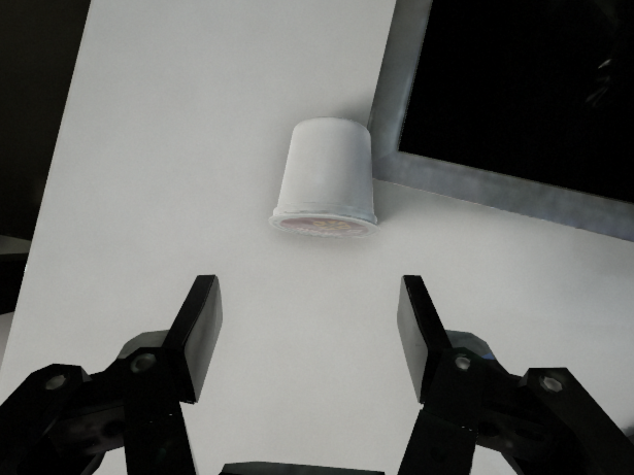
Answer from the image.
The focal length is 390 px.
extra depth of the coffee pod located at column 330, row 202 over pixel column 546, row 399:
69 millimeters
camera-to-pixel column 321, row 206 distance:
153 millimeters
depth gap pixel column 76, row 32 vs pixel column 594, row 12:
720 millimeters
